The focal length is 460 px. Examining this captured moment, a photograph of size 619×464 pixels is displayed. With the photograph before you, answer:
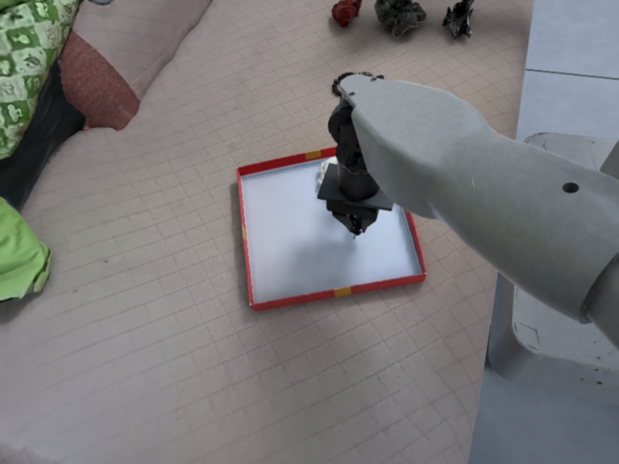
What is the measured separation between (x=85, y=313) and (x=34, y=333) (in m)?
0.080

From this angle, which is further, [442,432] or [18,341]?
[18,341]

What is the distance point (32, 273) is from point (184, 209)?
254 millimetres

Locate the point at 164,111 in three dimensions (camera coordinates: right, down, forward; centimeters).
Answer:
(-30.2, -25.2, 96.5)

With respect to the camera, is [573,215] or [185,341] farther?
[185,341]

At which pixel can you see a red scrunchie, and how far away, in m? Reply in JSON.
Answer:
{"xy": [338, 10], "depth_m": 1.004}

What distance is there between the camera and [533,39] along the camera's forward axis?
150.5cm

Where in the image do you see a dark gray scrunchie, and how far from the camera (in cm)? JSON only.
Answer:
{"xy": [393, 10], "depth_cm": 97.7}

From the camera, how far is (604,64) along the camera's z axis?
141.0cm

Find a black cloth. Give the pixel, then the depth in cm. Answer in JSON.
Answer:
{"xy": [45, 136], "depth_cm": 85.7}

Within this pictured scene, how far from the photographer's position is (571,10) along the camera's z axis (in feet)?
5.099

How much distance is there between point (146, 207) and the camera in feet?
2.697

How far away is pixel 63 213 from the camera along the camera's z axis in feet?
2.723

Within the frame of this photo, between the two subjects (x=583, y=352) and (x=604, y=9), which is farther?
(x=604, y=9)

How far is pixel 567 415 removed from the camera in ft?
3.053

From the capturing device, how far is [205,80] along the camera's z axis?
996 millimetres

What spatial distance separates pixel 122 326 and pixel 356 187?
41.5 cm

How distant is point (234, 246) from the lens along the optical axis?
0.765 m

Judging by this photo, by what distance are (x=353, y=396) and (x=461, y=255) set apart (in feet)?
0.892

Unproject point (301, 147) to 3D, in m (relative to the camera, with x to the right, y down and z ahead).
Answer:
(-0.014, -0.160, 0.869)
